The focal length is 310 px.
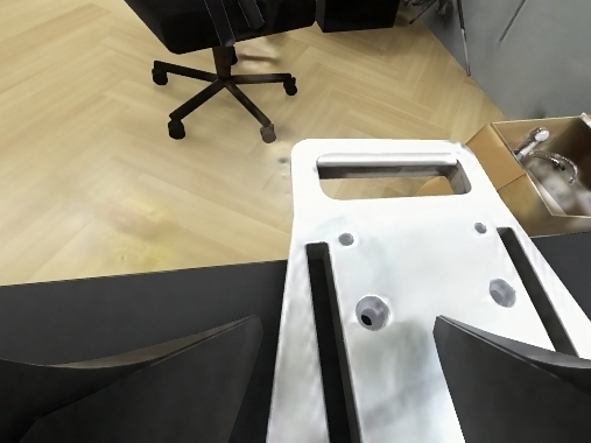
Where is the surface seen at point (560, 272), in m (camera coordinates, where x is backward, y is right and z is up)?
(-0.168, 0.171, -0.033)

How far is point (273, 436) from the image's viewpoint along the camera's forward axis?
111 mm

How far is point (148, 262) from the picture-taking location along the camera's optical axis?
966mm

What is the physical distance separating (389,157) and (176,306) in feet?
0.469

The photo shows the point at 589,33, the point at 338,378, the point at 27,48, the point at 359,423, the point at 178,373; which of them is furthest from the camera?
the point at 27,48

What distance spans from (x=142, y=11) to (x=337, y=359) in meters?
1.021

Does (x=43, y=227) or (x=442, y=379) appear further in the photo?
(x=43, y=227)

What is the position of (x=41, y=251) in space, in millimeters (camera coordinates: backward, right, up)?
(-980, -654, -83)

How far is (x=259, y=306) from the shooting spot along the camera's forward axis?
15.6 centimetres

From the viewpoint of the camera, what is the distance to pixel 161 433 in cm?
7.3

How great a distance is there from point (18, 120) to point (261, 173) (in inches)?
31.80

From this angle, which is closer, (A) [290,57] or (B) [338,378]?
(B) [338,378]

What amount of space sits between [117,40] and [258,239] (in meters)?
1.176

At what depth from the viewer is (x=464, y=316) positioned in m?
0.133

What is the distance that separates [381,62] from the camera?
63.82 inches

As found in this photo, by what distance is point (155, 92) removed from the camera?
1.361 m

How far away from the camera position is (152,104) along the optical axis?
132.3cm

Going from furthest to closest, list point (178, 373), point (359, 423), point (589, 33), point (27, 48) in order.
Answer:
point (27, 48)
point (589, 33)
point (359, 423)
point (178, 373)

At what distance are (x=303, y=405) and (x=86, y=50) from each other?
1.762 m

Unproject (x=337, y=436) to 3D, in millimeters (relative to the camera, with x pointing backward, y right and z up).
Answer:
(-126, 19, -90)

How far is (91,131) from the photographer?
4.033 feet

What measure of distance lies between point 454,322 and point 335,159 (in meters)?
0.117
